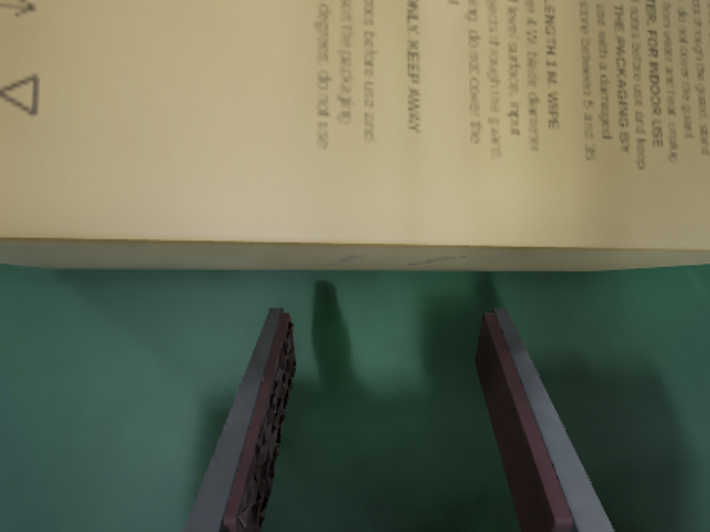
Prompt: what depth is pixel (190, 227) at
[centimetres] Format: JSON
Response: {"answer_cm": 7.2}

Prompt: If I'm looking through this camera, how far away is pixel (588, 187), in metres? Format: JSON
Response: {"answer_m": 0.085}

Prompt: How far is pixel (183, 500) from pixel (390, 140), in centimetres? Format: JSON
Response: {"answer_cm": 14.3}

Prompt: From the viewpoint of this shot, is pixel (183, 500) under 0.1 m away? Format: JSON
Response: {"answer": false}

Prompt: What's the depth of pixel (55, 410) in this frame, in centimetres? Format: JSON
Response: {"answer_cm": 14.7}

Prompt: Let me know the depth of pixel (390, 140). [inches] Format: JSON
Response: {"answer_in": 3.1}

